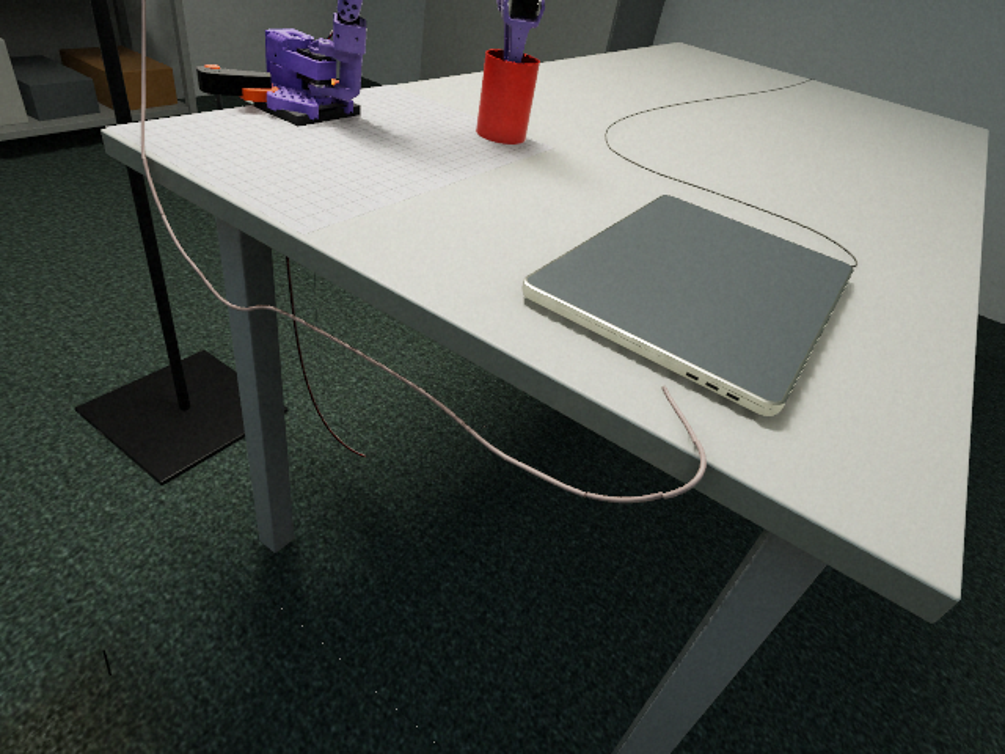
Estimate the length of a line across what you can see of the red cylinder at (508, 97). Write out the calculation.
Physical span ≈ 6.5 cm
Endpoints: (480, 93), (532, 101)
Span in pixels = √((532 − 480)² + (101 − 93)²) = 53 px
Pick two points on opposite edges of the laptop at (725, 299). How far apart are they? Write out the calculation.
Physical span ≈ 21.0 cm
Endpoints: (595, 234), (814, 344)
Span in pixels = √((814 − 595)² + (344 − 234)²) = 245 px
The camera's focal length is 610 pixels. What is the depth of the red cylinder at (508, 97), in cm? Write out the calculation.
Distance = focal length × physical span / span in pixels = 610 × 6.5 / 53 = 74.8 cm
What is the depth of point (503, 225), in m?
0.591
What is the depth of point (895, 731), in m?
1.028
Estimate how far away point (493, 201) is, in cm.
63.2
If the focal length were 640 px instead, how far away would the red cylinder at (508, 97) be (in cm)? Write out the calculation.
Distance = focal length × physical span / span in pixels = 640 × 6.5 / 53 = 78.5 cm
